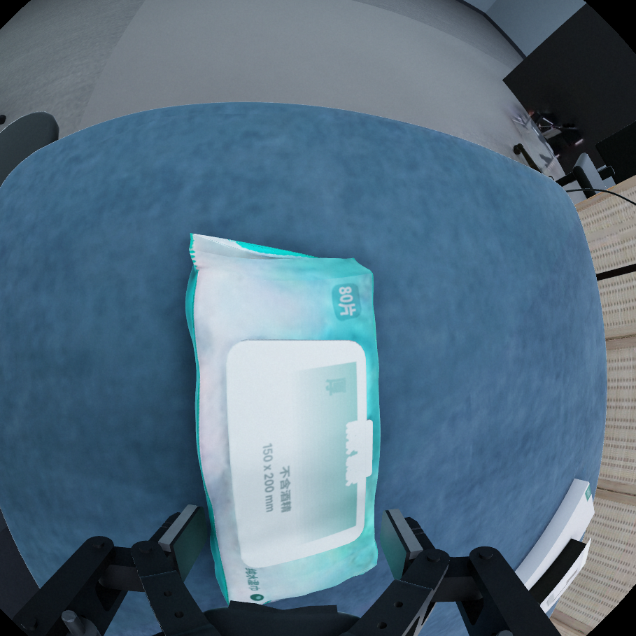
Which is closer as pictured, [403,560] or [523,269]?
[403,560]

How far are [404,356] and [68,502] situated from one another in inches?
9.56

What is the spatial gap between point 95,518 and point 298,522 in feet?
0.443

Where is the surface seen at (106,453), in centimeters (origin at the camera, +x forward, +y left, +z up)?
(12.4, 12.1, -7.8)

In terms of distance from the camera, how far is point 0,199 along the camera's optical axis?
0.370 ft

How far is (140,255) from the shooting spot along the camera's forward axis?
14.5 centimetres

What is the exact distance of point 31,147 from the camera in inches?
13.20

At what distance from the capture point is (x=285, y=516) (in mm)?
104

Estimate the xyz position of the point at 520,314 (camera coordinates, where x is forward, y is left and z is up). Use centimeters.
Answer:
(22.0, -18.4, 0.3)

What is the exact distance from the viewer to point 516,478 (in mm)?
201

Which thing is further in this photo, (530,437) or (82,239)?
(530,437)

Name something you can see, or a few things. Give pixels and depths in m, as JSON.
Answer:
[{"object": "thin black pole", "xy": [602, 277], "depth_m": 0.486}, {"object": "wipes", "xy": [311, 347], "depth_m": 0.121}]

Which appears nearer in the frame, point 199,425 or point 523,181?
point 199,425

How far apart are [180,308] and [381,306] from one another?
0.120m

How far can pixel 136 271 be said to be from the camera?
14.3 cm

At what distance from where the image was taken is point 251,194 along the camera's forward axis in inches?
6.59

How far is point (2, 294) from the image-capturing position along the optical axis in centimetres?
11.1

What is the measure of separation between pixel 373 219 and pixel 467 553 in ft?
0.977
